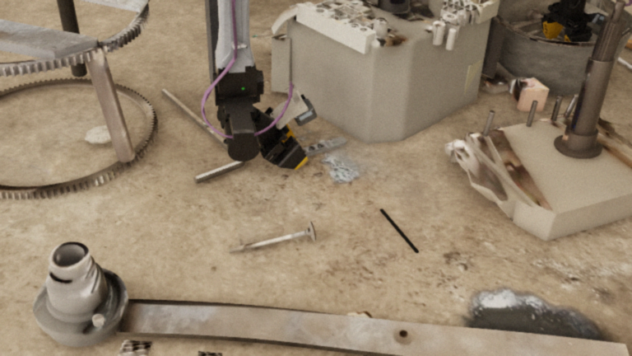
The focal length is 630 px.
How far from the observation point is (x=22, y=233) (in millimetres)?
1067

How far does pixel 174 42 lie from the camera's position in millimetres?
1651

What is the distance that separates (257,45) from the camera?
65.30 inches

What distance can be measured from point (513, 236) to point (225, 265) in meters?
0.507

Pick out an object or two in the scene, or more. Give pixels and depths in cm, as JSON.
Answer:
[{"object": "steel ring gear stand", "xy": [62, 49], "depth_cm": 101.2}, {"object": "grey holed bar", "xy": [325, 146], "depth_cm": 129.9}, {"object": "steel bearing hub", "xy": [95, 300], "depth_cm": 86.8}, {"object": "engine valve", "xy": [311, 228], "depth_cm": 106.8}]

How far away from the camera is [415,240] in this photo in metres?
1.099

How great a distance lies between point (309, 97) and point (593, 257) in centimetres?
66.4

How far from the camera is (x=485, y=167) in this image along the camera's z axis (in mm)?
1186

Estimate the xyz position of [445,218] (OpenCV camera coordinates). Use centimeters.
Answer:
(23.5, 7.4, 114.8)

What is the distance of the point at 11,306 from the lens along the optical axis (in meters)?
0.944

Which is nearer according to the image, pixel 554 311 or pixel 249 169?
pixel 554 311

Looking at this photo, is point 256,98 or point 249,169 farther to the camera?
point 249,169

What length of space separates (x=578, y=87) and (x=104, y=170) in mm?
1085

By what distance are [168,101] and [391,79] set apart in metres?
0.512

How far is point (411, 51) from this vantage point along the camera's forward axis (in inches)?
47.73

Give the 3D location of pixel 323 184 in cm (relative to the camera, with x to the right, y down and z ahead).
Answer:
(1.5, 1.2, 121.1)

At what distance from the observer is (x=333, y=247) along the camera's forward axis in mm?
1075

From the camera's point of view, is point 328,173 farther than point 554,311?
Yes
